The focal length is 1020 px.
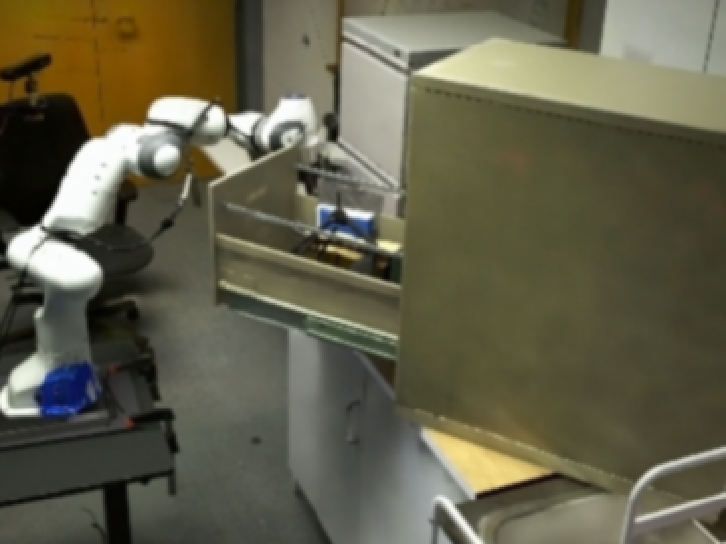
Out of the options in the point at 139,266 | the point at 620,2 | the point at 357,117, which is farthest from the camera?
the point at 139,266

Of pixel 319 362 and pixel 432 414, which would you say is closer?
pixel 432 414

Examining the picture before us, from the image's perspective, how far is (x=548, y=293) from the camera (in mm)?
1931

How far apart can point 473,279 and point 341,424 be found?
930 millimetres

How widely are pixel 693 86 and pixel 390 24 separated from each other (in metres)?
0.995

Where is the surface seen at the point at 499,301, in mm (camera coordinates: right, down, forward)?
(270, 59, 1994)

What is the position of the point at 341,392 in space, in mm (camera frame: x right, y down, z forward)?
(-58, 327, 2757)

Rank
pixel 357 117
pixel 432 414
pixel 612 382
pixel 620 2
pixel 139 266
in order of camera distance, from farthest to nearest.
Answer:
pixel 139 266 → pixel 357 117 → pixel 620 2 → pixel 432 414 → pixel 612 382

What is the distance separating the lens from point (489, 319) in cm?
202.1

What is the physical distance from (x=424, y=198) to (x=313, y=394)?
115.1cm

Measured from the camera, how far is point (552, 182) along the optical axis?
1.843 metres

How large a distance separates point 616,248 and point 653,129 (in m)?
0.233

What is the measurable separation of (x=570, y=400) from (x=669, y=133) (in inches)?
22.92

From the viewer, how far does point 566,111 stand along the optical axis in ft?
5.840

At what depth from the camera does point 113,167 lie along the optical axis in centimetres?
226.0

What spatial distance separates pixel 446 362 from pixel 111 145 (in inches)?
34.50

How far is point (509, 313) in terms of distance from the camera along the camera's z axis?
199.2cm

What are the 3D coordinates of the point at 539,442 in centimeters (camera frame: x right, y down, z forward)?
(36.2, 35.0, 207.0)

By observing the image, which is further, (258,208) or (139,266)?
(139,266)

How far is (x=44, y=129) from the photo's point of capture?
3.936m

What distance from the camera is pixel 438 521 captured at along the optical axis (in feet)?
6.414

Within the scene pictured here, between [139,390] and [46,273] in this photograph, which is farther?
[139,390]

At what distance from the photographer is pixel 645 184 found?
5.759ft
